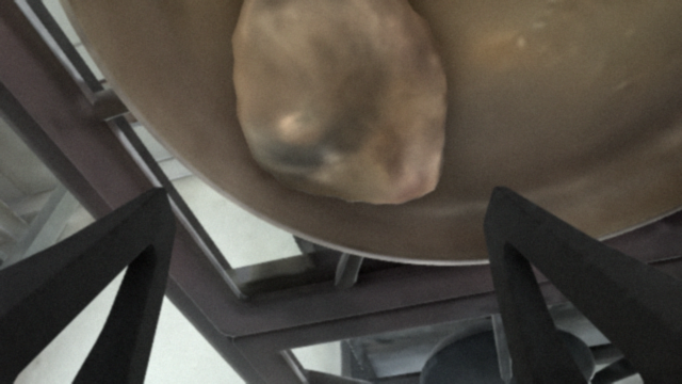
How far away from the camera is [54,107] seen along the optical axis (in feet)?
0.529

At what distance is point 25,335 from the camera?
0.064 metres

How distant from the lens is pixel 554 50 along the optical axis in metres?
0.146

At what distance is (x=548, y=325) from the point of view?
0.333 ft

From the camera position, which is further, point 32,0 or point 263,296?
point 263,296

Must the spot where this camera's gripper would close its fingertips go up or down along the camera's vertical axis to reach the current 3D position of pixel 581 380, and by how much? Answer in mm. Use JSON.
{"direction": "down", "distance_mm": 37}

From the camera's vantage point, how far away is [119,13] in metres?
0.123

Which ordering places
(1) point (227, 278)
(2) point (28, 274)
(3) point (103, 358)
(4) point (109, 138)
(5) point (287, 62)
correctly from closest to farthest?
(2) point (28, 274) → (3) point (103, 358) → (5) point (287, 62) → (4) point (109, 138) → (1) point (227, 278)

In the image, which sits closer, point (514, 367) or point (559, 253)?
point (559, 253)

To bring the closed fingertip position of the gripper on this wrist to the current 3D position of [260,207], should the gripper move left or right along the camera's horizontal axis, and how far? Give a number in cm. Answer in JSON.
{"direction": "left", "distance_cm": 2.5}

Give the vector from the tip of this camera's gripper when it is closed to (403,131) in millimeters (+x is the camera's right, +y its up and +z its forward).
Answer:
(24, 24, 32)

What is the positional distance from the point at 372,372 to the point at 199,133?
1.402 ft

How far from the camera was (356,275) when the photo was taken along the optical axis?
0.227m

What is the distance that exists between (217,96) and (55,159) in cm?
8.2

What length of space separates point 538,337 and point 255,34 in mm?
108

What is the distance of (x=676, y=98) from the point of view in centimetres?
15.3

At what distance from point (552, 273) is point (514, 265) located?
0.021 metres

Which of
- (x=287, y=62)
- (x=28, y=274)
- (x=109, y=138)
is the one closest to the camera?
(x=28, y=274)

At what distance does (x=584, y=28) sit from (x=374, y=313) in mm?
167

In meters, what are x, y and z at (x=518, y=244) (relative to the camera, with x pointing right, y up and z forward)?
(0.040, -0.012, 0.101)

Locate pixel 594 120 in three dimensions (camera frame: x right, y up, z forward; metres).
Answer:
(0.091, 0.026, 0.162)

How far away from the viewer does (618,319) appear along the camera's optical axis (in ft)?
0.225

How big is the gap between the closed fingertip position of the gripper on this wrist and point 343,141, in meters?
0.040

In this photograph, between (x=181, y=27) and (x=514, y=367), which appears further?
(x=181, y=27)

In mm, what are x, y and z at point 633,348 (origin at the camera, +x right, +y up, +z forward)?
(43, -23, 66)

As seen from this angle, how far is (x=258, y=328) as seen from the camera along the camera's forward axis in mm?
254

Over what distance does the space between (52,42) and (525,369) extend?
0.562 feet
